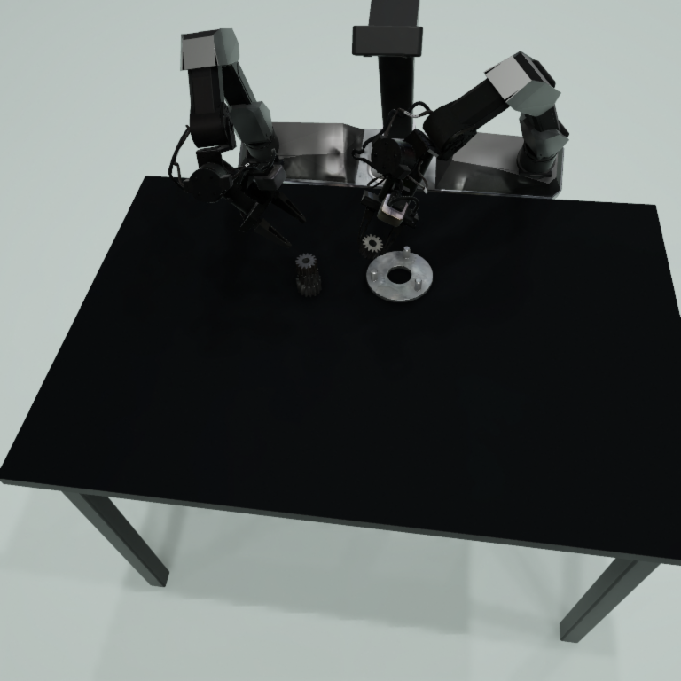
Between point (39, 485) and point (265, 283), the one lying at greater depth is point (265, 283).
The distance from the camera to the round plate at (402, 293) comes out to 1.32 metres.
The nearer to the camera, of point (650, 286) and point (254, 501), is point (254, 501).
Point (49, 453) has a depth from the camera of 1.15 metres.
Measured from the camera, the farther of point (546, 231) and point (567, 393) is point (546, 231).
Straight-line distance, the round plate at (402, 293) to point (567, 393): 0.37 metres.
